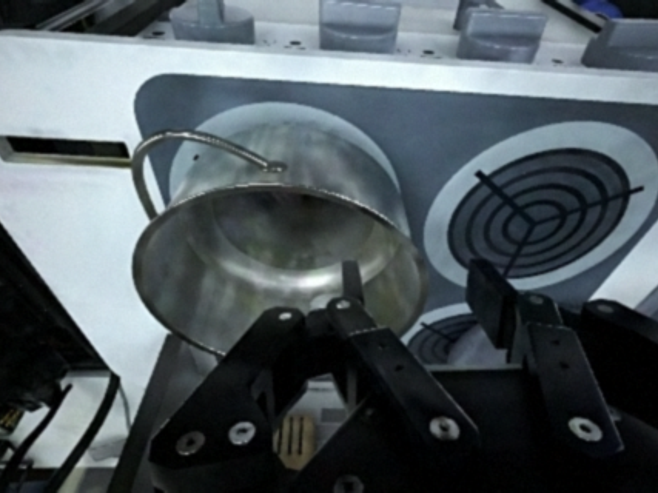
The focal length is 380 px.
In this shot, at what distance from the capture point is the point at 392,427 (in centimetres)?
7.8

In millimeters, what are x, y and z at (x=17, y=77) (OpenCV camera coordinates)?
(-123, -67, 153)

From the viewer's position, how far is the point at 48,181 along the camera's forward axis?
18.8 centimetres

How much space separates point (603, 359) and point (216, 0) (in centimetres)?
20.2

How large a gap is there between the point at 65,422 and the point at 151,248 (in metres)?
0.528

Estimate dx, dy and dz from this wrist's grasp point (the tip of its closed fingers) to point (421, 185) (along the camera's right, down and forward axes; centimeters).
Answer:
(0.8, -4.4, 1.6)

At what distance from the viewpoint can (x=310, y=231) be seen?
0.677 ft

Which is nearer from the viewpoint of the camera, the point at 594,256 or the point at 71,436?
the point at 594,256

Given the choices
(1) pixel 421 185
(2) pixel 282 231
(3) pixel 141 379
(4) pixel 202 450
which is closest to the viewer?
(4) pixel 202 450

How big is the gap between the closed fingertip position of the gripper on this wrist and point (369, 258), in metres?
0.052

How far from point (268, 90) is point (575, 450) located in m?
0.149

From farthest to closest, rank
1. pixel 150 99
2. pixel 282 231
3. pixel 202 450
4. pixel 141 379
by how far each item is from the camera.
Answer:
pixel 141 379
pixel 282 231
pixel 150 99
pixel 202 450

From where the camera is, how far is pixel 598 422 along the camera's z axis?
2.68 inches

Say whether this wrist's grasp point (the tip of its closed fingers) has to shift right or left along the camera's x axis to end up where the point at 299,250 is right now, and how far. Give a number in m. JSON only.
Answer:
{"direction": "left", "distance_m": 0.054}

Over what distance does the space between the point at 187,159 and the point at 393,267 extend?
115 mm

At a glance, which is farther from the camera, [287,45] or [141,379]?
[141,379]

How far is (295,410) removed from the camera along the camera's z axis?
0.329m

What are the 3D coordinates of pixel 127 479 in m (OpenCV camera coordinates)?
(-0.113, 0.131, 0.215)

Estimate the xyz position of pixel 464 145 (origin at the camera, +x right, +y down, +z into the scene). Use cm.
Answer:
(6.2, -4.6, 16.9)

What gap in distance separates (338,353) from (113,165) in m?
0.143

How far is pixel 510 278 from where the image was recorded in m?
0.232

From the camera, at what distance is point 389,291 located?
19.7cm

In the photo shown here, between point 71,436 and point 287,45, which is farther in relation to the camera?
point 71,436

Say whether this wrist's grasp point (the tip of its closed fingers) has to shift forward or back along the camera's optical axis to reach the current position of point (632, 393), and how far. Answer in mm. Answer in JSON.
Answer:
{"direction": "back", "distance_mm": 59}

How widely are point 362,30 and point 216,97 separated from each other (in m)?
0.079

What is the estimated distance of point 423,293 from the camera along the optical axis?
0.510 feet

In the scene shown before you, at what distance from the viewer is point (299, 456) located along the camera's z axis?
0.291 metres
